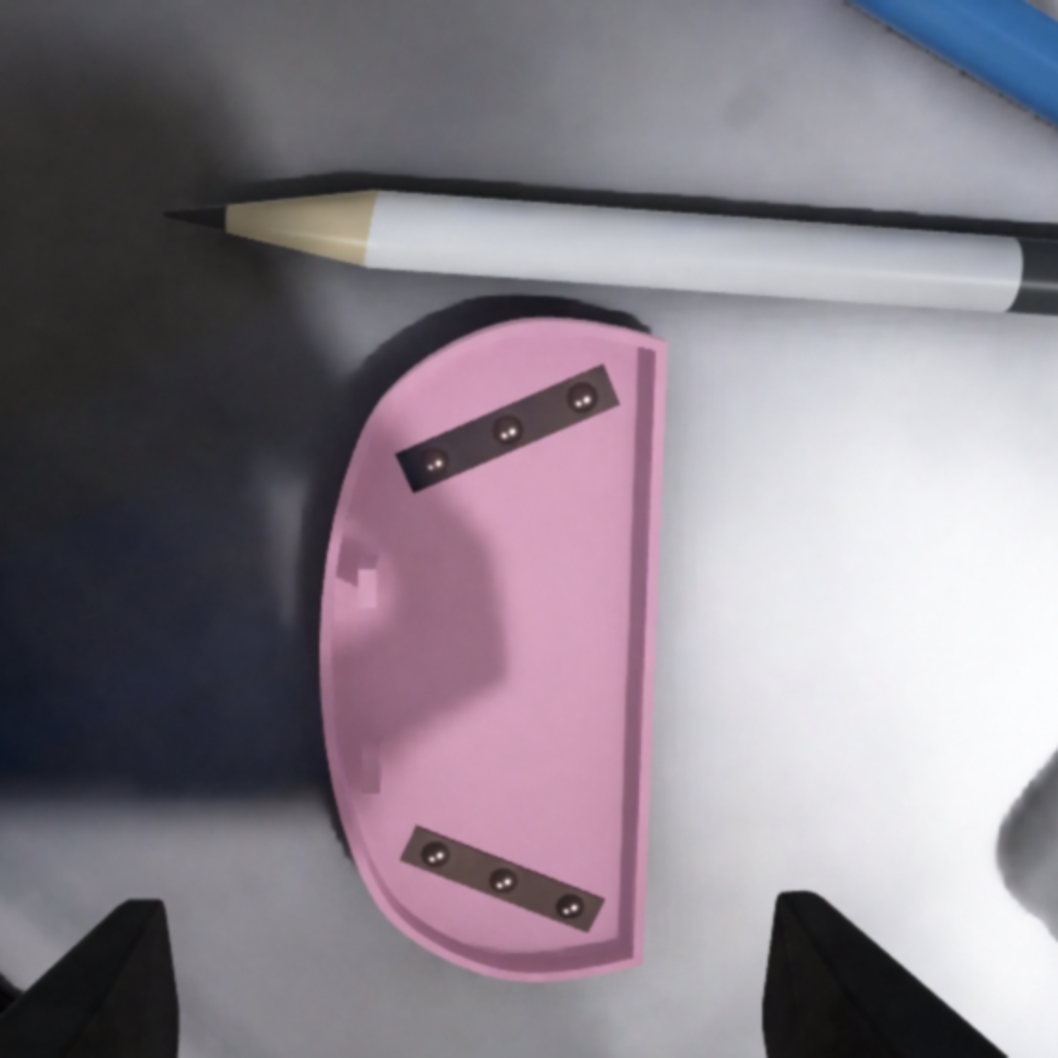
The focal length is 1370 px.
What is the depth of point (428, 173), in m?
0.132
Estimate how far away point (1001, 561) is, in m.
0.144
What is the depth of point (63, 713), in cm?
14.6
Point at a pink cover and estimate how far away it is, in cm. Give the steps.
Location: (447, 702)
Edge pixels: (474, 971), (500, 323)
Span in the image = sqrt((500 - 474)^2 + (971 - 323)^2) = 649 px
True span ≈ 7.1 cm
Depth = focal length * true span / span in the image = 1370 * 7.1 / 649 = 15.0 cm
